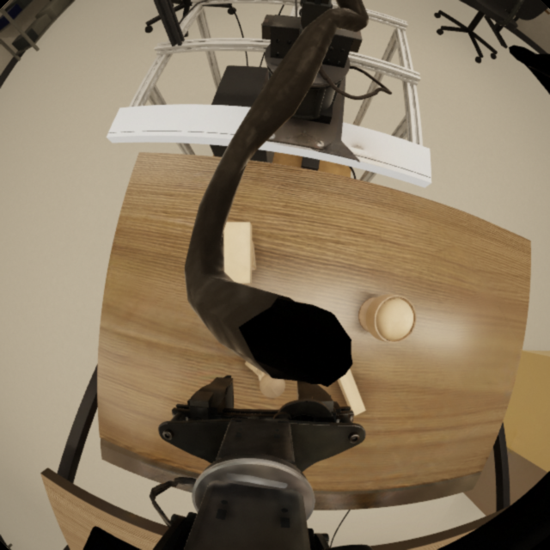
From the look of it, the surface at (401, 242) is 29.4 cm from the camera.
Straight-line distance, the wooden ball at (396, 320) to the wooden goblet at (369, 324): 3.1 cm.
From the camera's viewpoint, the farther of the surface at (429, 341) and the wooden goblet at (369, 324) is the surface at (429, 341).
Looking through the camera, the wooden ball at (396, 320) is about 21.9 cm away.
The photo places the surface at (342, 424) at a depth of 11.0 cm.
